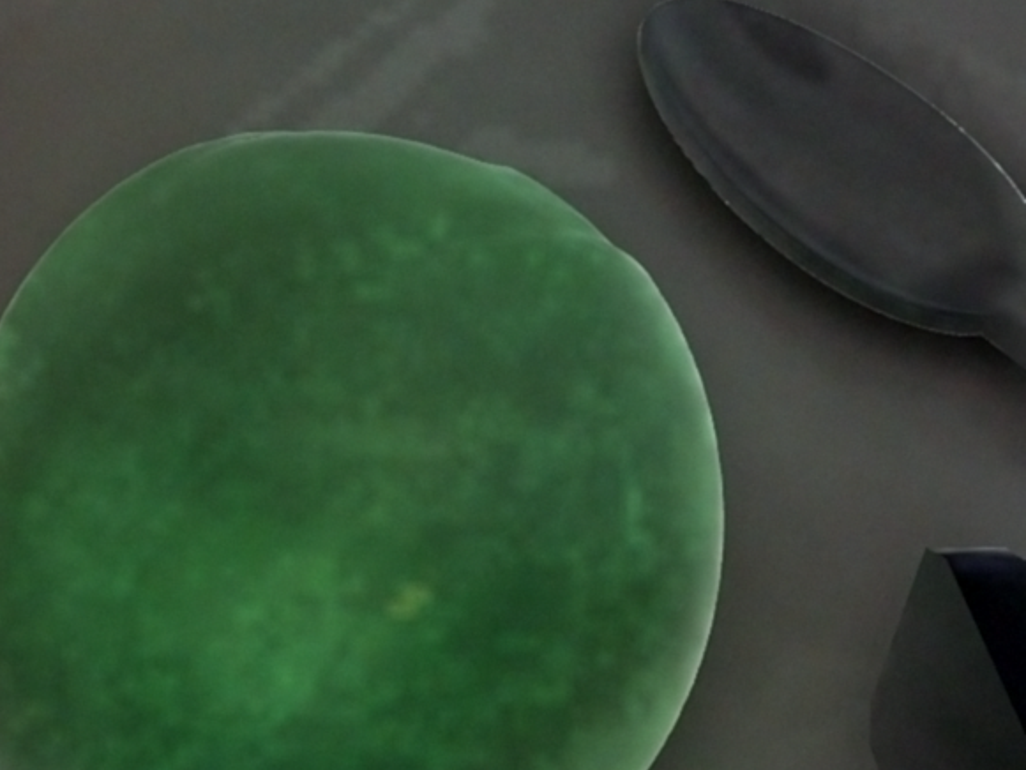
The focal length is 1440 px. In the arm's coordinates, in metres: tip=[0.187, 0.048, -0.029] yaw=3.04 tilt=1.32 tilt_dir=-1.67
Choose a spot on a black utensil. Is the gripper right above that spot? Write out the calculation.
Black utensil: at (747, 103)
Spot straight below the gripper: (317, 678)
Error right in the picture: about 0.055 m
Error up in the picture: about 0.079 m
Picture right, in the arm's axes = (cos(yaw), sin(yaw)) = (cos(3.04), sin(3.04)) = (-0.995, 0.101)
Picture up, in the arm's axes = (-sin(yaw), cos(yaw)) = (-0.101, -0.995)
Move = error right * picture right + error up * picture up = 0.055 * (-0.995, 0.101) + 0.079 * (-0.101, -0.995) = (-0.063, -0.073) m
Target = tip + move = (0.187, 0.048) + (-0.063, -0.073) = (0.124, -0.025) m
Distance to move = sqrt((-0.063)^2 + (-0.073)^2) = 0.096 m
Lined up (within 0.02 m)? 0.096 >= 0.02, so no
